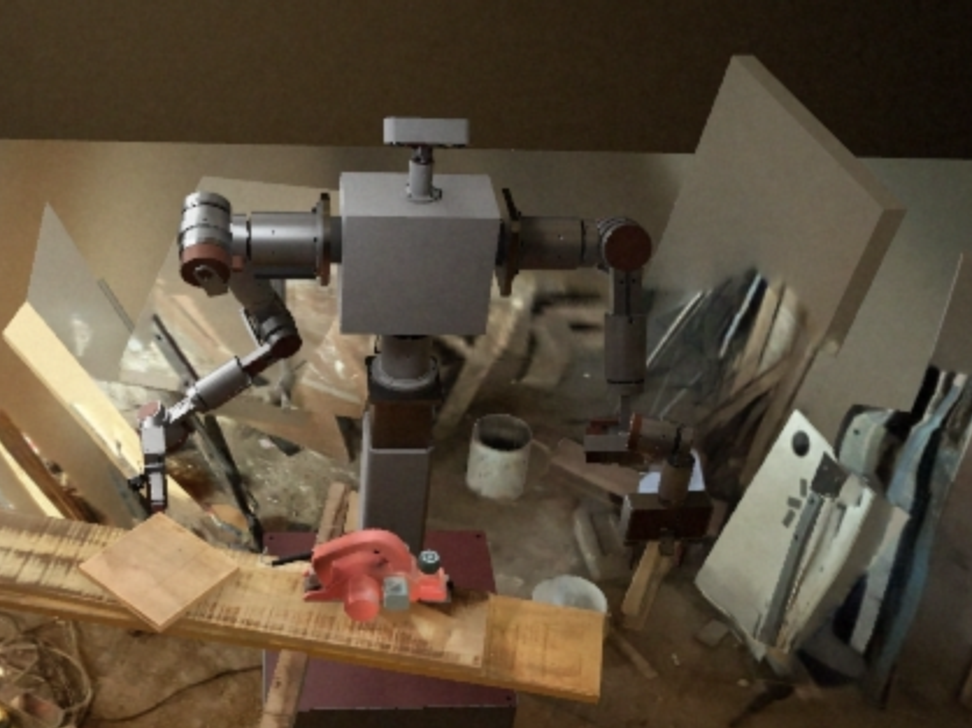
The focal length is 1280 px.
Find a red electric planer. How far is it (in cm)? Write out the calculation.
Location: (359, 577)
Opposite edges: (354, 533), (371, 618)
Apparent span = √((371 − 354)² + (618 − 533)²) = 87 px
Physical span ≈ 15.8 cm
Distance from the camera = focal length × physical span / apparent span = 1280 × 15.8 / 87 = 232.5 cm
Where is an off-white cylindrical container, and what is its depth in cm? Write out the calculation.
Location: (494, 484)
Opposite edges: (492, 502), (505, 414)
Apparent span = √((505 − 492)² + (502 − 414)²) = 89 px
Physical span ≈ 27.1 cm
Distance from the camera = focal length × physical span / apparent span = 1280 × 27.1 / 89 = 389.8 cm
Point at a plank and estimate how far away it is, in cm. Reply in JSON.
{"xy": [554, 650], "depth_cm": 233.4}
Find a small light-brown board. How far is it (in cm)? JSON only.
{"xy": [187, 568], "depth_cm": 238.1}
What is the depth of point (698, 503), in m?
2.276
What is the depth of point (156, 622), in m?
2.276
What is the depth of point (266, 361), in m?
2.725
